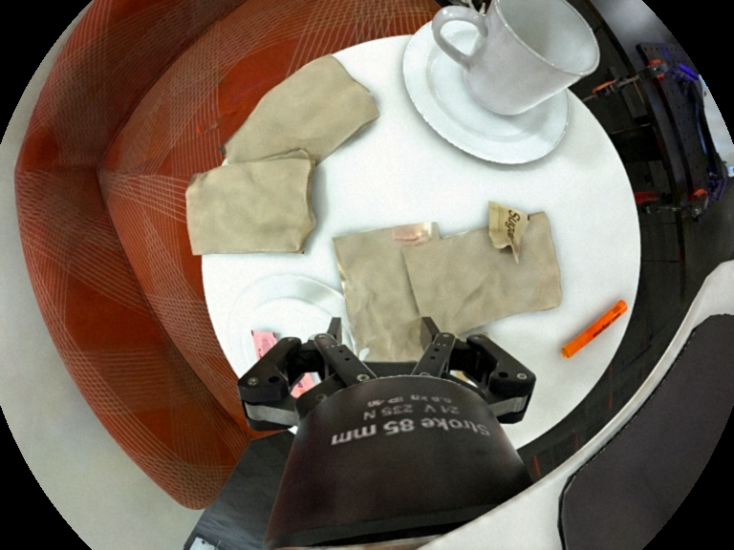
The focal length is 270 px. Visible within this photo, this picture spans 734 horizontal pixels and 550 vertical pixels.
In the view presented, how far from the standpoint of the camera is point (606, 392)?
1.088 meters

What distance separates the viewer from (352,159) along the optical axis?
25.2cm

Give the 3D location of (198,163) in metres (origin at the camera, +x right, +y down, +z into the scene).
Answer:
(-0.409, -0.270, 0.523)

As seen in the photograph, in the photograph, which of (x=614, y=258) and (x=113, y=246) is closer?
(x=614, y=258)

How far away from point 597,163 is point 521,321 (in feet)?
0.723

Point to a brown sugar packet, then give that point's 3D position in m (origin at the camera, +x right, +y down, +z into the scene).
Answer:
(506, 231), at (0.139, -0.044, 0.242)

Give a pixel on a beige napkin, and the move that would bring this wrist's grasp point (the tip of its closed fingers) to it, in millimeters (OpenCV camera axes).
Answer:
(492, 280), offset (121, -36, 52)

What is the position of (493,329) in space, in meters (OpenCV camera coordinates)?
(0.145, 0.063, 0.280)

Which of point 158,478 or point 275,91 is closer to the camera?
point 275,91

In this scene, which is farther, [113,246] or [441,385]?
[113,246]

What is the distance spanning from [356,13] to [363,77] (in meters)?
0.432

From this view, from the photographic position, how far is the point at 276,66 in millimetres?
455

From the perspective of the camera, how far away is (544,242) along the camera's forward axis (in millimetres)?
245

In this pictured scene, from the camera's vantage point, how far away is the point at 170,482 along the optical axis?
0.429 meters

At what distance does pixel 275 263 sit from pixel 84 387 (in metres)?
0.697

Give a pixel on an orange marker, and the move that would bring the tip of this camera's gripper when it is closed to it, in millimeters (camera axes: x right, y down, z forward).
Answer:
[589,336], offset (272, 37, 43)

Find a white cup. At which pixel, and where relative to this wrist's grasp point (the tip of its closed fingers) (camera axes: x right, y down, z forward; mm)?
(554, 35), offset (154, -253, -85)

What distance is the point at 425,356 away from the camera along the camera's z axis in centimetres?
12.5

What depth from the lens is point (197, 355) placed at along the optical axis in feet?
2.170

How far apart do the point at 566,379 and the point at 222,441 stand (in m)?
0.918

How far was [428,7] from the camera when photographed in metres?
0.393
